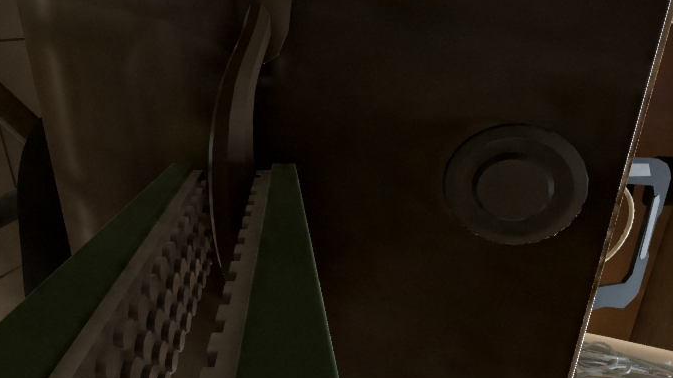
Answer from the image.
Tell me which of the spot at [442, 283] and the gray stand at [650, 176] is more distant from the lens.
The gray stand at [650, 176] lies farther out.
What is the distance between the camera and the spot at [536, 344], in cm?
Estimated at 9.4 cm.
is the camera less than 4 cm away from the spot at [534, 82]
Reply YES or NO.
NO
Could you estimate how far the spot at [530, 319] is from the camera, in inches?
About 3.6 in.
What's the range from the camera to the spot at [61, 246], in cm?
Estimated at 45.8 cm.
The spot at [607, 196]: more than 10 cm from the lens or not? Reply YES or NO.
NO
